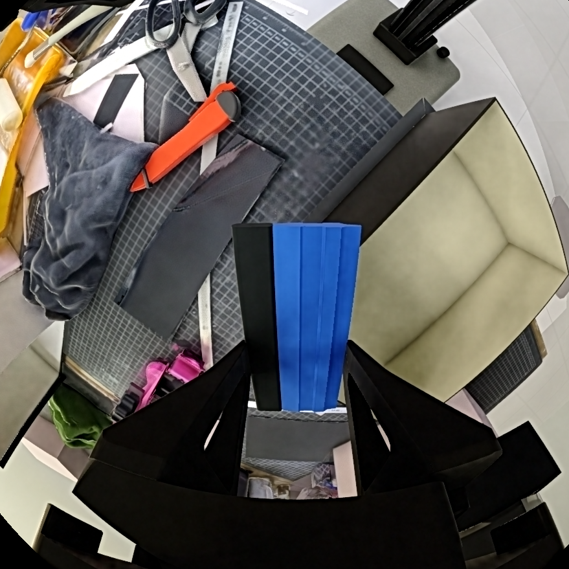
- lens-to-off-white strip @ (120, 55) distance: 16 centimetres
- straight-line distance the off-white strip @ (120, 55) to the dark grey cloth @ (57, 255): 23 centimetres
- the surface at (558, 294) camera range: 87 centimetres
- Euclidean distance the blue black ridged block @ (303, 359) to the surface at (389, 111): 23 centimetres
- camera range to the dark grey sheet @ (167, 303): 29 centimetres
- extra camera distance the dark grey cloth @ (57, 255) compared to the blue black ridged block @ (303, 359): 11 centimetres
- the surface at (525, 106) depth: 68 centimetres
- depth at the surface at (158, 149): 20 centimetres
